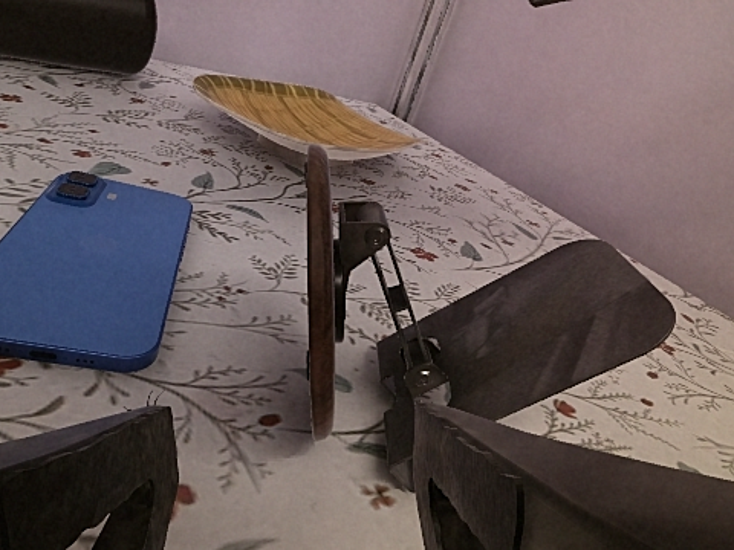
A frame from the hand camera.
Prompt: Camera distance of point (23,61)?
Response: Estimated at 45 cm.

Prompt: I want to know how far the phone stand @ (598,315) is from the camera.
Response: Estimated at 18 cm.

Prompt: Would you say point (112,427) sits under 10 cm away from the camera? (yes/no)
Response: Yes.

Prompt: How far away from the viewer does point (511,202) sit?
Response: Maybe 56 cm.

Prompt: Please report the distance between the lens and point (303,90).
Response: Around 55 cm.

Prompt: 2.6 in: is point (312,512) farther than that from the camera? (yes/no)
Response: Yes.

